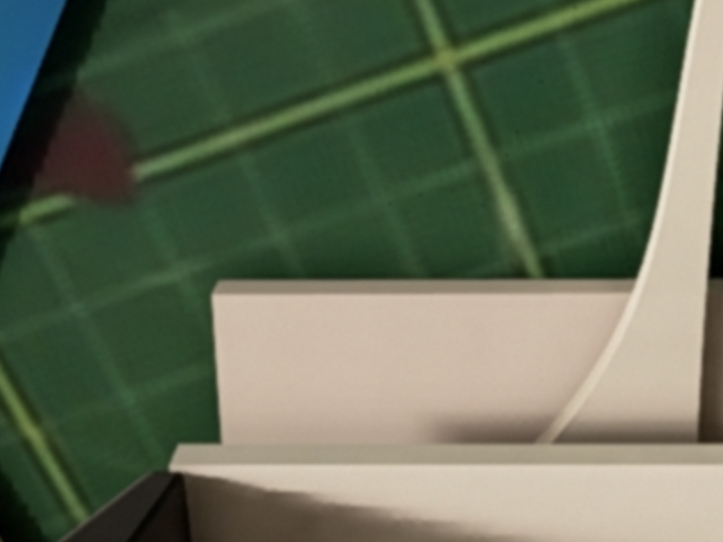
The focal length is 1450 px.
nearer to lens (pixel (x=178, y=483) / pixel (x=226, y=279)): Pixel (x=178, y=483)
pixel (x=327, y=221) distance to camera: 0.131 metres
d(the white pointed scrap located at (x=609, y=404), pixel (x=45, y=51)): 0.057 metres
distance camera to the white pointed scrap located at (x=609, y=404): 0.128 metres
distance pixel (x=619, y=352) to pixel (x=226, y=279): 0.036 metres
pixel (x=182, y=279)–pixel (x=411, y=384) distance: 0.023 metres
